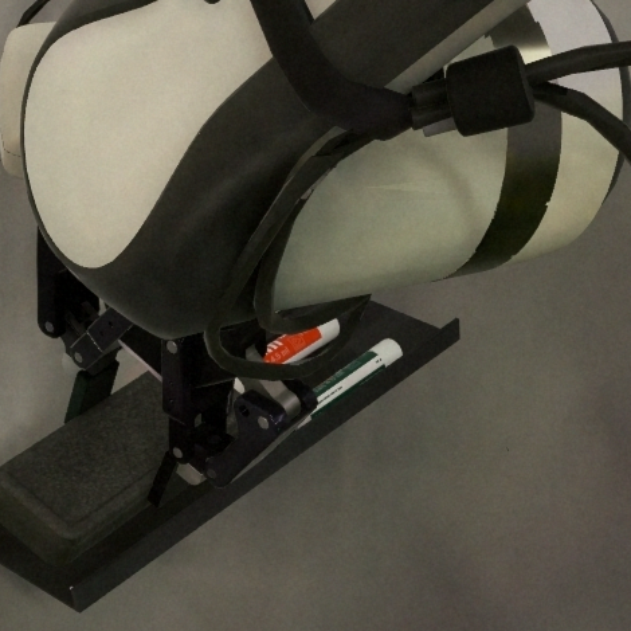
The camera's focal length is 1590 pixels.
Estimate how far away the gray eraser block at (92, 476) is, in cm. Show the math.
Actual span ~ 5.2 cm
Opposite edges: (59, 427), (124, 524)
Span in the image = sqrt((124 - 59)**2 + (524 - 427)**2) = 117 px
Distance from the camera = focal length * actual span / span in the image = 1590 * 5.2 / 117 = 70.7 cm
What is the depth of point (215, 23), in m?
0.370
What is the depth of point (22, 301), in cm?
74.0
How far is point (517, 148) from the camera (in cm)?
44.2
